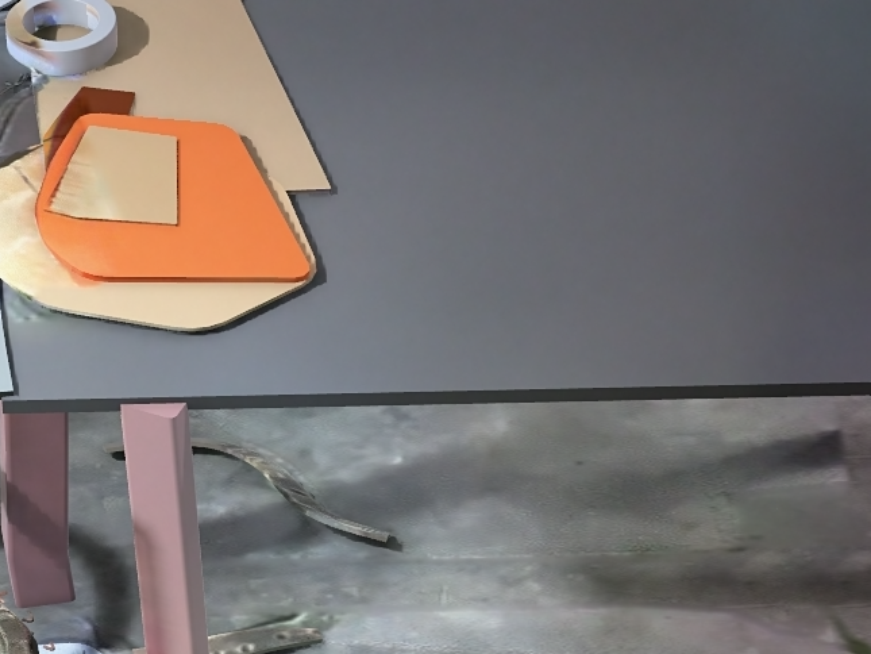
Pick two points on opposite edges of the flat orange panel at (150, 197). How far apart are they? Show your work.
Real size: about 17.7 cm
Opposite edges: (36, 197), (272, 197)
Apparent size = 272 - 36 = 236 px
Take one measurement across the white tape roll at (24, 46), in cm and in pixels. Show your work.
Real size: about 8.7 cm
Opposite edges: (6, 37), (117, 37)
Apparent size = 117 - 6 = 111 px
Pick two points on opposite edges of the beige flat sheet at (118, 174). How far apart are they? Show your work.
Real size: about 8.5 cm
Opposite edges: (65, 171), (176, 179)
Apparent size = sqrt((176 - 65)^2 + (179 - 171)^2) = 111 px
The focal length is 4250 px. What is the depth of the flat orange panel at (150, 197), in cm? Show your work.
Depth = focal length * real size / apparent size = 4250 * 17.7 / 236 = 318.8 cm
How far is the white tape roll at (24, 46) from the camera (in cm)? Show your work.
Depth = focal length * real size / apparent size = 4250 * 8.7 / 111 = 333.1 cm
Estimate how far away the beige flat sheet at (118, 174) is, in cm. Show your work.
Depth = focal length * real size / apparent size = 4250 * 8.5 / 111 = 325.5 cm
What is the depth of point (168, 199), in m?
3.186
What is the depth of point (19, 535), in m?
3.630
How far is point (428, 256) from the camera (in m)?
3.147
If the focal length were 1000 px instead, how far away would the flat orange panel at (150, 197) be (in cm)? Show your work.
Depth = focal length * real size / apparent size = 1000 * 17.7 / 236 = 75.0 cm
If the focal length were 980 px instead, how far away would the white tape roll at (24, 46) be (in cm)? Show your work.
Depth = focal length * real size / apparent size = 980 * 8.7 / 111 = 76.8 cm
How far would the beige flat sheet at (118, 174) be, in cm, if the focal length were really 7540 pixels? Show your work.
Depth = focal length * real size / apparent size = 7540 * 8.5 / 111 = 577.4 cm
